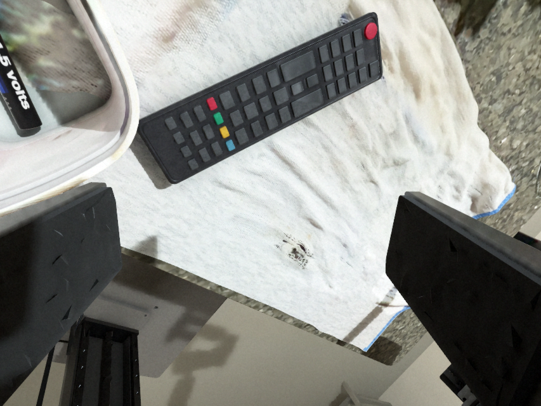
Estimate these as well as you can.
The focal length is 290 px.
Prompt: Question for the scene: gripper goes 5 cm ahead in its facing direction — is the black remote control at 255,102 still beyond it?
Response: yep

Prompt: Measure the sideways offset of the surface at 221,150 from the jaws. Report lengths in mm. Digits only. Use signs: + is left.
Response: +24

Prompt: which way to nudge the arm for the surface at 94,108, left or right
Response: left

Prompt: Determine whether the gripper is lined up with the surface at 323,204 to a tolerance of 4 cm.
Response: nope

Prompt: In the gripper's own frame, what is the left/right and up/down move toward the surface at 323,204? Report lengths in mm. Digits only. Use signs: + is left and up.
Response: [-58, -54]

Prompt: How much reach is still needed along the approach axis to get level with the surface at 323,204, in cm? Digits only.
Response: 18.3

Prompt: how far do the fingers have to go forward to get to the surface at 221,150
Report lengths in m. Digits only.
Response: 0.113

